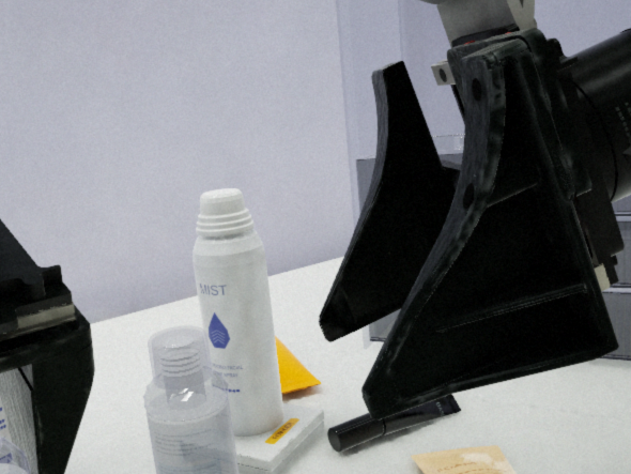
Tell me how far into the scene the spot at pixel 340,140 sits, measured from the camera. Estimated at 36.3 inches.
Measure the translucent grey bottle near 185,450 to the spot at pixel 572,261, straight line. The distance is about 8.6 inches.
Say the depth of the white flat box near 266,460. Maybe 16.2 inches.
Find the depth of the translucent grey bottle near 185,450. Estimated at 13.7 inches.
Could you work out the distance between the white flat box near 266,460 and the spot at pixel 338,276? About 6.3 inches, straight-line.
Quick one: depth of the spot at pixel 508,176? I'd estimate 8.3 inches.
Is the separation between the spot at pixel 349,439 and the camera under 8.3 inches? No.
